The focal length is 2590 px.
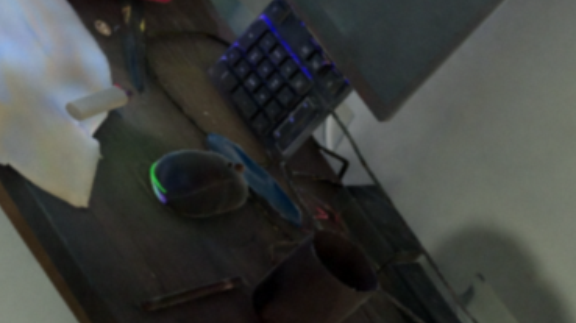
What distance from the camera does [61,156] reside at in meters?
2.351

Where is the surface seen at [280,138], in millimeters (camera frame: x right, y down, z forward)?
(-8, -23, 2581)

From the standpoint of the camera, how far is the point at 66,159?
2.352 metres

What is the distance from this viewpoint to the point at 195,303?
233.7 centimetres

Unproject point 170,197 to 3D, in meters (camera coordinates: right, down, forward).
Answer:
(-0.109, 0.033, 2.408)

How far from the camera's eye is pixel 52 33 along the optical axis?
2.480 meters

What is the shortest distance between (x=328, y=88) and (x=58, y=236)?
0.389 m

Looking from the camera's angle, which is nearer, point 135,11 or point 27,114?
point 27,114

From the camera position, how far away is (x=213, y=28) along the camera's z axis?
2.712m

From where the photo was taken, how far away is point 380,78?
2476 millimetres

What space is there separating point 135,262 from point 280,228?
239 mm

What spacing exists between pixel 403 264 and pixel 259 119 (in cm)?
20.4

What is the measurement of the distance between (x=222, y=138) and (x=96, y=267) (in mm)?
304

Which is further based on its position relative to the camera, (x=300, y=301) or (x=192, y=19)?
(x=192, y=19)

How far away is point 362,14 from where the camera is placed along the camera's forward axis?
2.486 meters

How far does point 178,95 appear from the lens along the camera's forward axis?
257.2 centimetres
